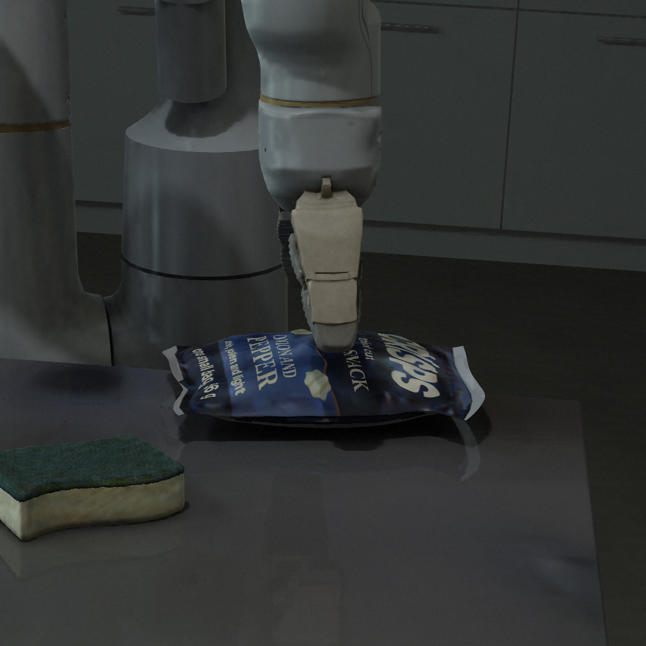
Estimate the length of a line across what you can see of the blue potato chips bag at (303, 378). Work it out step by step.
Actual size ≈ 20.8 cm
Edge pixels: (175, 378), (474, 378)
Size in the image = 474 - 175 = 299 px
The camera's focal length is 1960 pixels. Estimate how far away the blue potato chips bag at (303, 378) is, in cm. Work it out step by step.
Distance from the camera = focal length · actual size / size in the image = 1960 · 20.8 / 299 = 136.3 cm
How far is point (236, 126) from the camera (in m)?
1.583
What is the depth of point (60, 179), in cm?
158.0
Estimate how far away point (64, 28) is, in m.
1.566
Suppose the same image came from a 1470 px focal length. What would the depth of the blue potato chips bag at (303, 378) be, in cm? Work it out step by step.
Distance from the camera = focal length · actual size / size in the image = 1470 · 20.8 / 299 = 102.3 cm
